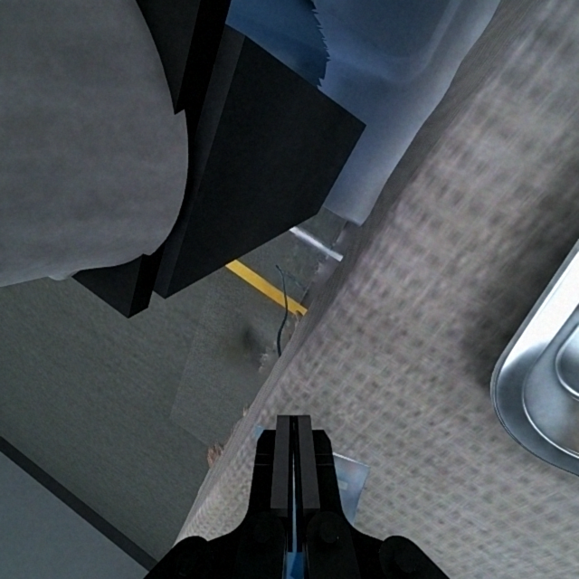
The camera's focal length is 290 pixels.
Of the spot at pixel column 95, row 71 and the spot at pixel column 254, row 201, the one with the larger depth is the spot at pixel column 254, row 201.
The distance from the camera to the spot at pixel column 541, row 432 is 10.8 centimeters.
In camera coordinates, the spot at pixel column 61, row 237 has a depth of 10.9 centimeters.
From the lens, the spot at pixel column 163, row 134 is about 11.7 centimeters away.
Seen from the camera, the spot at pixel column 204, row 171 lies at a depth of 14.2 centimeters.
